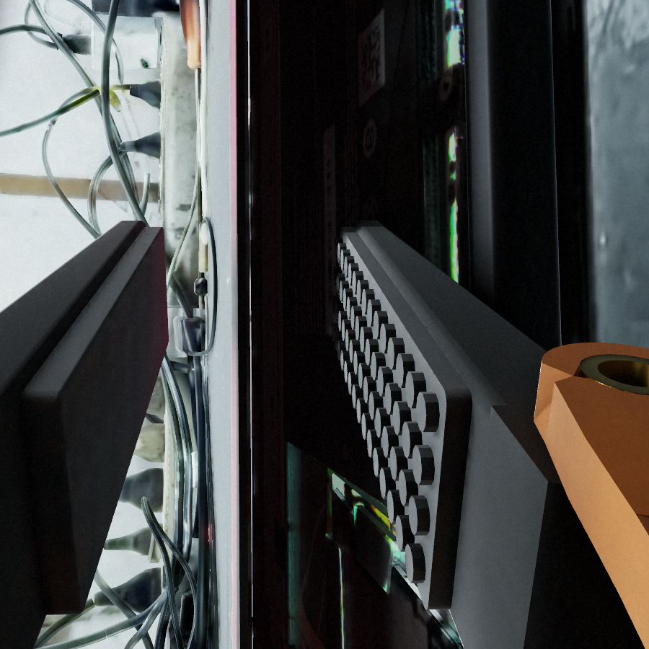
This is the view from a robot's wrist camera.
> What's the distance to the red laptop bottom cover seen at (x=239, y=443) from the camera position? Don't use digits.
Ten centimetres
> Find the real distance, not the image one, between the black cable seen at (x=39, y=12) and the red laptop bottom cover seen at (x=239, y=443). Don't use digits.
Fifty-nine centimetres
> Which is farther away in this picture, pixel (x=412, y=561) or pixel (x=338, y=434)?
Pixel (x=338, y=434)
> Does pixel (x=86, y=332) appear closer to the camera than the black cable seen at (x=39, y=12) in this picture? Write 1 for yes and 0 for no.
1
